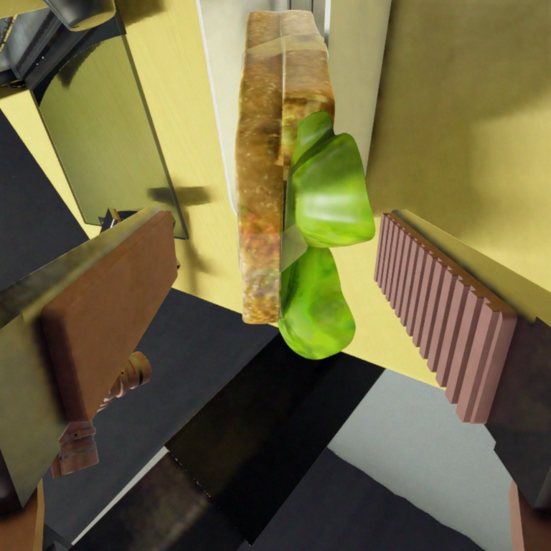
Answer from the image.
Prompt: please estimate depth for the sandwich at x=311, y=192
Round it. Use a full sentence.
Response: Looking through the camera, the sandwich at x=311, y=192 is about 0.11 m away.

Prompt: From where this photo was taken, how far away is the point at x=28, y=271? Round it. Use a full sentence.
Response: The point at x=28, y=271 lies at roughly 1.11 m from the camera.

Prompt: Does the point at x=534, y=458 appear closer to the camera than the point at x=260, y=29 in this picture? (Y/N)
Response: Y

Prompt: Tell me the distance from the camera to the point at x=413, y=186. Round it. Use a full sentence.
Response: Relative to the camera, the point at x=413, y=186 sits at a depth of 0.21 m.

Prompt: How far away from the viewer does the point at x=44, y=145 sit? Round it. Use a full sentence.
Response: Looking through the camera, the point at x=44, y=145 is about 0.66 m away.

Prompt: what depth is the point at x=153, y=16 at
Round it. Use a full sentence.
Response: Relative to the camera, the point at x=153, y=16 sits at a depth of 0.27 m.

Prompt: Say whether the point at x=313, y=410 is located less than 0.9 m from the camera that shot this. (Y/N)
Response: Y

